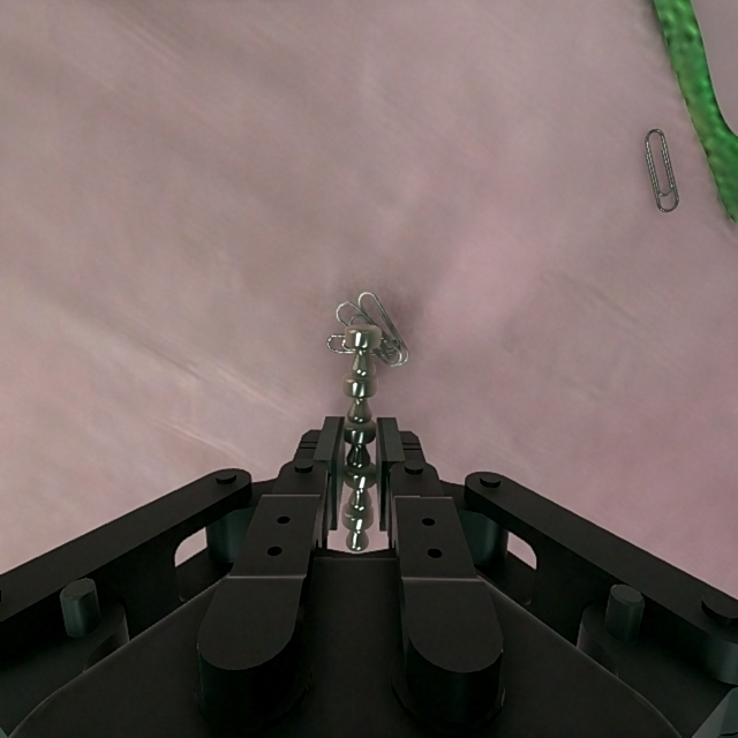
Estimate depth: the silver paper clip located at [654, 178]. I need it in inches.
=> 6.3
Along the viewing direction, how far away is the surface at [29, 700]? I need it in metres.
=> 0.062
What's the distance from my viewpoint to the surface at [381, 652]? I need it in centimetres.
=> 6.3
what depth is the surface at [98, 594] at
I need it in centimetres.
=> 7.8
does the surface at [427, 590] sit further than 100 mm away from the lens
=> No
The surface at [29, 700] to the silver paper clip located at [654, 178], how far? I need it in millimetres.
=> 213
